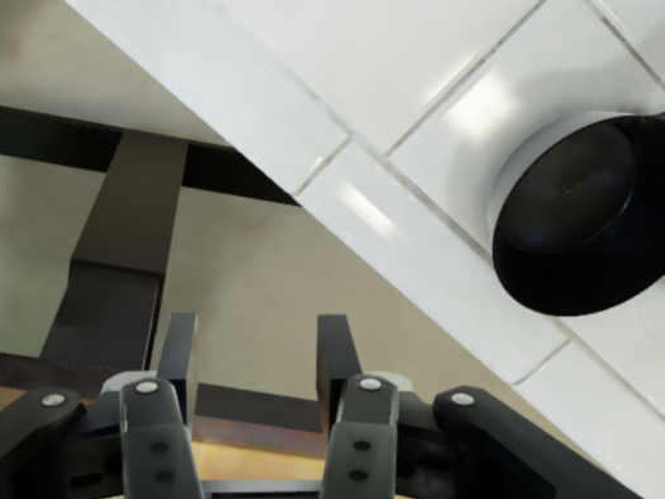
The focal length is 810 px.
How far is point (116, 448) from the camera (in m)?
0.165
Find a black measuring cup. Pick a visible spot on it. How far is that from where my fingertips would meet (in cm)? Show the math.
Where the fingertips would meet: pixel (256, 351), depth ≈ 21.7 cm
Black measuring cup: pixel (610, 170), depth ≈ 36.3 cm
Forward = object depth - fingertip depth = 36.3 - 21.7 = 14.6 cm
Right of the fingertips ≈ 15.9 cm
Down from the fingertips ≈ -6.4 cm
Straight-line distance = √(forward² + right² + down²) = √(14.6² + 15.9² + (-6.4)²) = 22.5 cm
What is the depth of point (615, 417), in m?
0.425
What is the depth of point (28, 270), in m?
1.397
